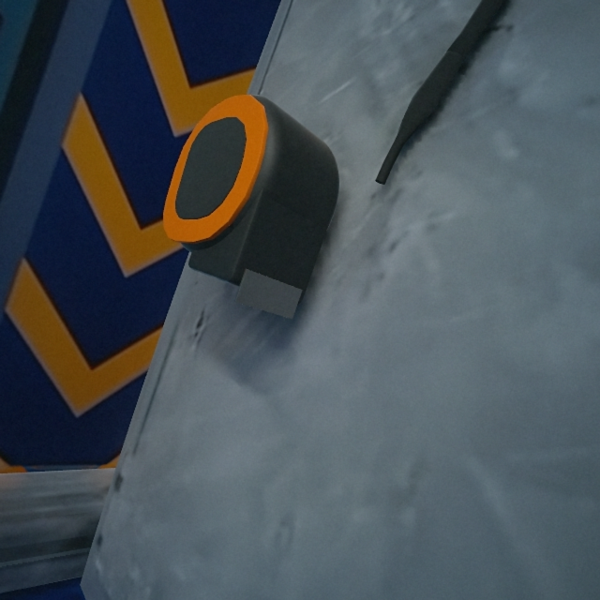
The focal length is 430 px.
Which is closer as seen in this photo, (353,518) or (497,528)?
(497,528)

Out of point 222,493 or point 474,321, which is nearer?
point 474,321

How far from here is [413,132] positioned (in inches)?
4.65

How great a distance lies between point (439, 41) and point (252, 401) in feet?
0.40

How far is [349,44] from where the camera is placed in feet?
0.50

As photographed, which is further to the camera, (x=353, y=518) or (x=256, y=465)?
(x=256, y=465)

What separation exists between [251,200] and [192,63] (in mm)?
170

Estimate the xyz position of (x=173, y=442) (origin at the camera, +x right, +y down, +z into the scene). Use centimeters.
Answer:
(-5.0, 5.6, 17.0)

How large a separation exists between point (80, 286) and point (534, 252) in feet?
0.69

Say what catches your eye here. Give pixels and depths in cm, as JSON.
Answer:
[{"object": "thin black rod", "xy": [427, 99], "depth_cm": 11.5}]

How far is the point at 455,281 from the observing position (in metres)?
0.10

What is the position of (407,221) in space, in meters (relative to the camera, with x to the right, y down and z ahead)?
(0.029, -0.021, 0.116)

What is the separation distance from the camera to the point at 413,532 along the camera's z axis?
0.10 m

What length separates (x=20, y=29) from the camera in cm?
18.5

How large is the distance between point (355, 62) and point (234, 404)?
0.12 metres

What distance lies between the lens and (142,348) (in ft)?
0.84

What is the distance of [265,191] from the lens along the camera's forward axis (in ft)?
0.36

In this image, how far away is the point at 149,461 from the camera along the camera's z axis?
0.18 meters
